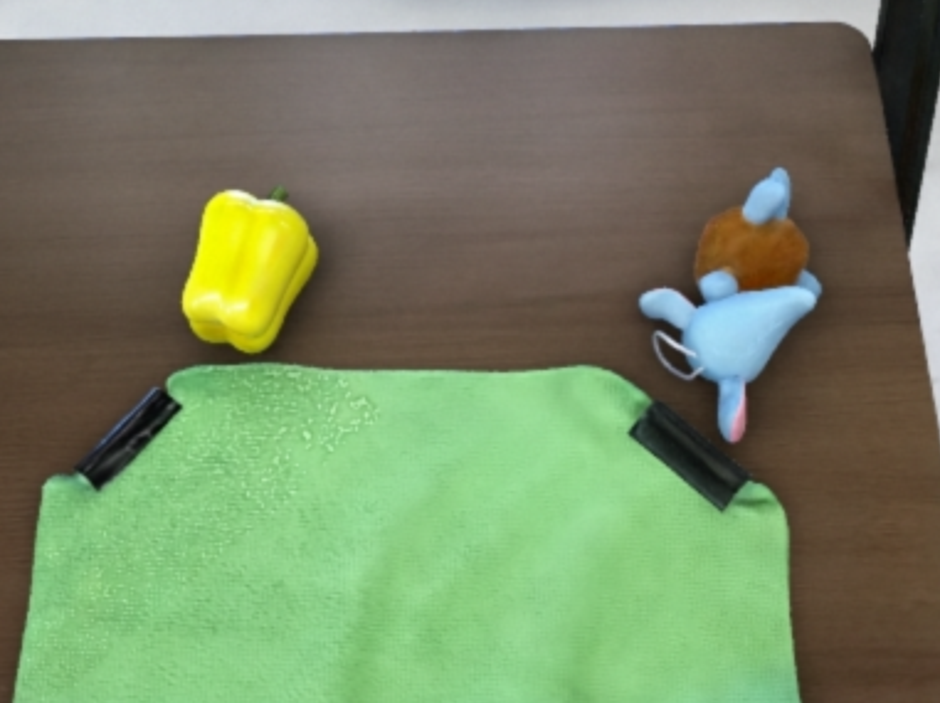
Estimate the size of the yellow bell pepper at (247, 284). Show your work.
Physical size ~ 6.9 cm
Edges: (232, 344), (272, 190)
Size in the image = sqrt((272 - 232)**2 + (344 - 190)**2) = 159 px
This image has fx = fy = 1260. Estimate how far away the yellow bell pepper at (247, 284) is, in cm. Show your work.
Depth = focal length * physical size / size in the image = 1260 * 6.9 / 159 = 54.7 cm
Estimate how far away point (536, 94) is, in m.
0.579
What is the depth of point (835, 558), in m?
0.497
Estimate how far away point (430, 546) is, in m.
0.494
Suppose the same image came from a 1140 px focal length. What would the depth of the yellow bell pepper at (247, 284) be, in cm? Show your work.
Depth = focal length * physical size / size in the image = 1140 * 6.9 / 159 = 49.5 cm
